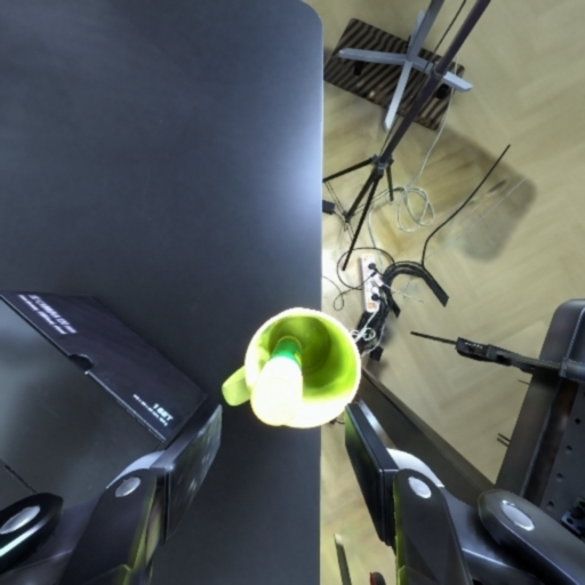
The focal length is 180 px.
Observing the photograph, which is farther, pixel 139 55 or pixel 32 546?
pixel 139 55

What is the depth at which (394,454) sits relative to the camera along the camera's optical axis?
64 mm

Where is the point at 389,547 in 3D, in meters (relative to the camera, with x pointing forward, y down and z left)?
(0.879, 1.271, -0.481)

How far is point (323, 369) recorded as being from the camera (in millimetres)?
195

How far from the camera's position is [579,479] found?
0.18 metres

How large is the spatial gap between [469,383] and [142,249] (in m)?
1.43

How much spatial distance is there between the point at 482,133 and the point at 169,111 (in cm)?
163.7

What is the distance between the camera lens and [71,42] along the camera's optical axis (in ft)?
0.83

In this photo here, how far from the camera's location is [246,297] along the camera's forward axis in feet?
0.75

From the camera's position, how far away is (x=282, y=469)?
0.21 m

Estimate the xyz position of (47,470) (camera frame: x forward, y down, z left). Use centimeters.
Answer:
(14.5, 14.5, 20.1)

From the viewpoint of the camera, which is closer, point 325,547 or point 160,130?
point 160,130

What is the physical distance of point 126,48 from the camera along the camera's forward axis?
253mm

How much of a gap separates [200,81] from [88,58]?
166 mm

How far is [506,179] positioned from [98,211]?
5.737 ft

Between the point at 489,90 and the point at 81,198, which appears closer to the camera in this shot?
the point at 81,198

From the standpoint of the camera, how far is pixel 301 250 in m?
0.23
